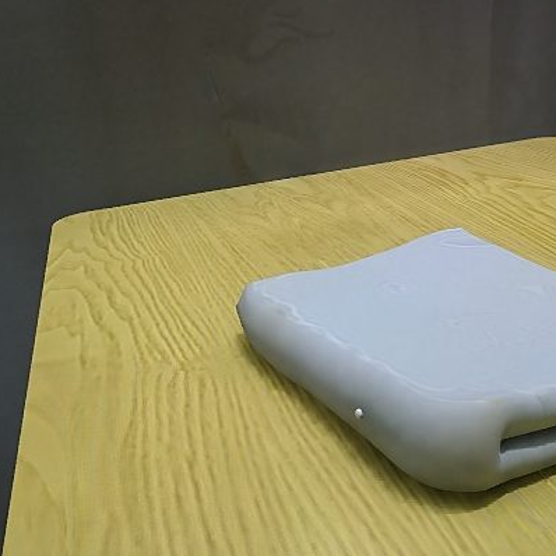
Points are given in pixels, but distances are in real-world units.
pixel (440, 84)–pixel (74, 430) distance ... 60.2 cm
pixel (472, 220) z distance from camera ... 52.5 cm
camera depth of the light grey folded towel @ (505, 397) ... 21.8 cm
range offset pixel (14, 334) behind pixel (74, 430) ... 41.8 cm
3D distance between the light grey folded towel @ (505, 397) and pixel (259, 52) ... 54.1 cm
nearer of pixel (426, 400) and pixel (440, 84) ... pixel (426, 400)
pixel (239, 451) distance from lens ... 27.2 cm
